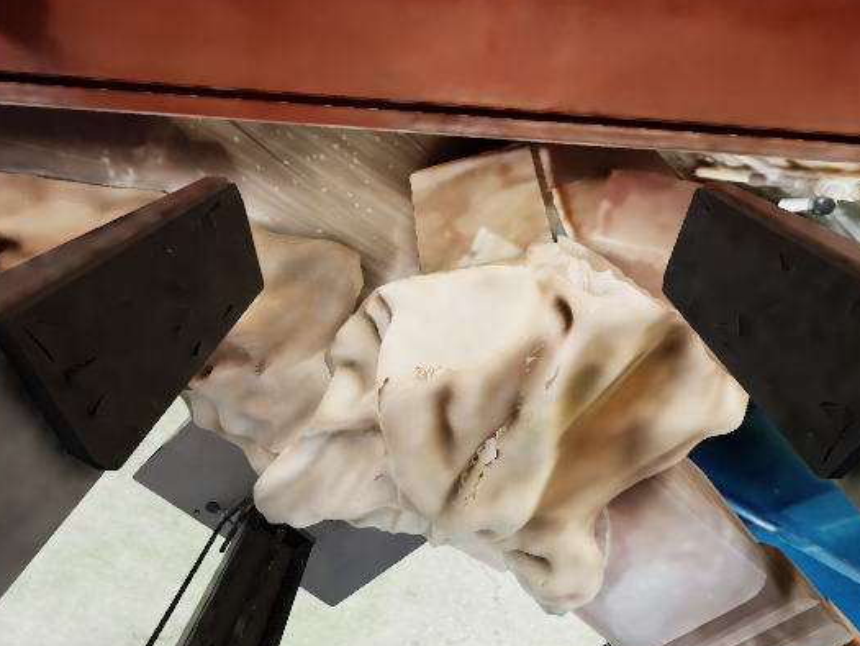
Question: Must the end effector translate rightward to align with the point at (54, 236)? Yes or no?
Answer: No.

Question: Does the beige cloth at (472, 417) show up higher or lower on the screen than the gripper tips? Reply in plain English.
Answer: The beige cloth at (472, 417) is lower in the photo.

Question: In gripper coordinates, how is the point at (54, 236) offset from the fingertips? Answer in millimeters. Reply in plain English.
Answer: Move the gripper 182 millimeters left, 39 millimeters down and 83 millimeters forward.

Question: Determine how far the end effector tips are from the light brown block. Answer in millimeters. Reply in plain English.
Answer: 106 millimeters.

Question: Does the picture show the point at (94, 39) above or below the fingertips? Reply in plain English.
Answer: In the picture, the point at (94, 39) is above the fingertips.

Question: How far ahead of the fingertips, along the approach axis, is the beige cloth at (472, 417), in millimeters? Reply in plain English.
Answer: 8 millimeters from the fingertips.

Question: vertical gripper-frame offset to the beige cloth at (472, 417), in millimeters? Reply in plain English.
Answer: Approximately 65 millimeters down.

